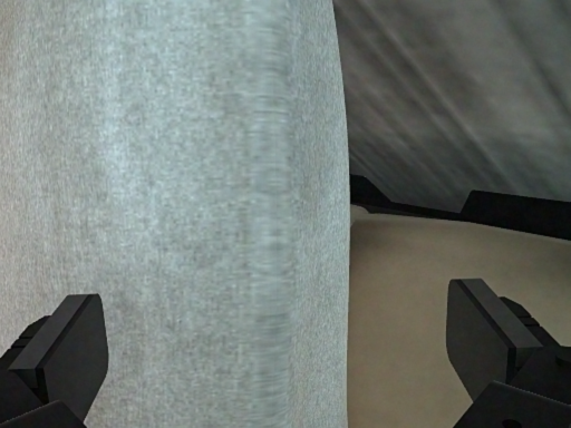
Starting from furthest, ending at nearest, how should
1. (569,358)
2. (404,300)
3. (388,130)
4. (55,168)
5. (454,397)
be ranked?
1. (388,130)
2. (404,300)
3. (454,397)
4. (55,168)
5. (569,358)

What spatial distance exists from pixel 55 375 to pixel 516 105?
11.76 inches

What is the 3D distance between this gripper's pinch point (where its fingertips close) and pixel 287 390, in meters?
0.031

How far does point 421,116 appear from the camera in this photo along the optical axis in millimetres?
404

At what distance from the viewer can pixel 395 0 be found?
305 mm

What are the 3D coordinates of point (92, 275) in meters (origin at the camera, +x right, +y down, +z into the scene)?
(-0.059, 0.019, 0.179)

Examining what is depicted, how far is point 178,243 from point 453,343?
0.079 metres

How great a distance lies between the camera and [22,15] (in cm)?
18.9

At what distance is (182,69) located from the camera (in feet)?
0.536

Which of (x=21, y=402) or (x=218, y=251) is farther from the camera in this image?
(x=218, y=251)

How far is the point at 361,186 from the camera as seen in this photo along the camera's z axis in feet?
1.852

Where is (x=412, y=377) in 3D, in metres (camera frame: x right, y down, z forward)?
(0.077, 0.100, 0.359)

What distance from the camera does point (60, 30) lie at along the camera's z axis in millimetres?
175

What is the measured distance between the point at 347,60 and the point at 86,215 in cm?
25.3

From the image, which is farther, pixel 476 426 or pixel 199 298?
pixel 199 298

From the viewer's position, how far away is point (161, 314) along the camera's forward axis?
0.557ft

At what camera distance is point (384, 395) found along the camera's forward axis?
36.7 centimetres

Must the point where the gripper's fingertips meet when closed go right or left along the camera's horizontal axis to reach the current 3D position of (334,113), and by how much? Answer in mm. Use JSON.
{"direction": "right", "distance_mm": 20}

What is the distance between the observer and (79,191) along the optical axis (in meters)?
0.178

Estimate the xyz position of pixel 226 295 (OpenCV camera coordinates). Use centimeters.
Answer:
(-1.6, 2.3, 16.4)

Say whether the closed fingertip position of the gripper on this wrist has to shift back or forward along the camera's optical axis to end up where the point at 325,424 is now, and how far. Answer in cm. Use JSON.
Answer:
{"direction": "forward", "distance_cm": 7.9}

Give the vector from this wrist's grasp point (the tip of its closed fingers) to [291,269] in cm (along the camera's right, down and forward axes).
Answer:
(0.4, -0.9, 1.7)

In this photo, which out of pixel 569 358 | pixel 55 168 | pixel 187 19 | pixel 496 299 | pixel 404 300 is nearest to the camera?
pixel 569 358

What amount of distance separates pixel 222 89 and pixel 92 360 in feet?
0.256

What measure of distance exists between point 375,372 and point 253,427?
23.1 cm

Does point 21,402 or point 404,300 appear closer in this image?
point 21,402

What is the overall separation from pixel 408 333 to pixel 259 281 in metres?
0.238
